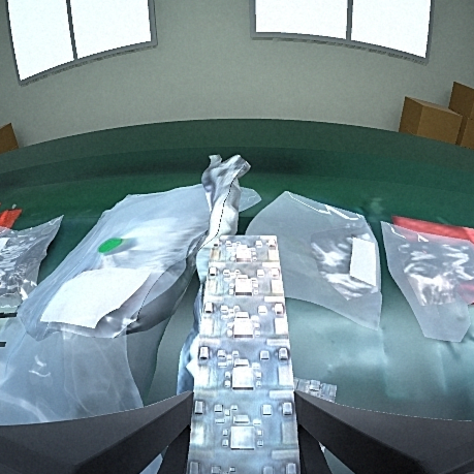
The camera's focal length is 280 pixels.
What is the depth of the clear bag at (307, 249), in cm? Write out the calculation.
Real size ≈ 15.5 cm
Endpoints: (247, 227), (380, 277)
Size in the image = sqrt((380 - 247)^2 + (277 - 227)^2) = 142 px
Distance from the camera = focal length * real size / size in the image = 280 * 15.5 / 142 = 30.6 cm
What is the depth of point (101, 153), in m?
0.570
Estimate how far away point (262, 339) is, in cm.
10.7
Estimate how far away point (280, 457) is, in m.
0.071
